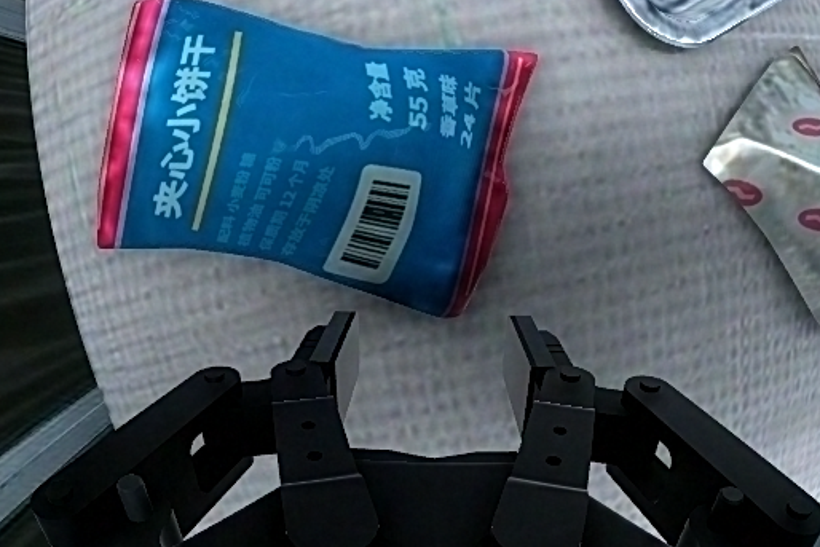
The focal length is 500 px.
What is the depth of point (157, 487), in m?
0.079
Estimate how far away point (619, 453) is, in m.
0.105
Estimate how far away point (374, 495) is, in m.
0.075
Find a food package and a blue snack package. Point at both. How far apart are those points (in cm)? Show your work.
Food package: at (764, 144), depth: about 19.3 cm
Blue snack package: at (187, 153), depth: about 18.4 cm
Gap in the image plane: about 25.5 cm
Depth gap = 19.3 - 18.4 = 0.9 cm
Total distance = sqrt(gap in the image plane^2 + depth gap^2) = sqrt(25.5^2 + 0.9^2) = 25.5 cm
